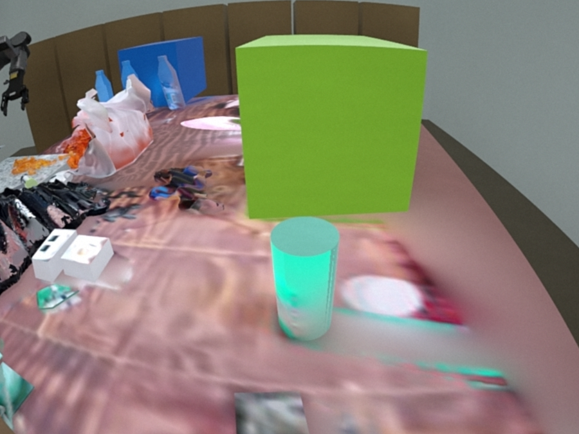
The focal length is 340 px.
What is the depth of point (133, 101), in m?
0.759
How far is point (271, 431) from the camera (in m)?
0.223
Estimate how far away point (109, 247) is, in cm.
42.7
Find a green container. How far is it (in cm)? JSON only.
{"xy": [297, 268], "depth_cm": 26.7}
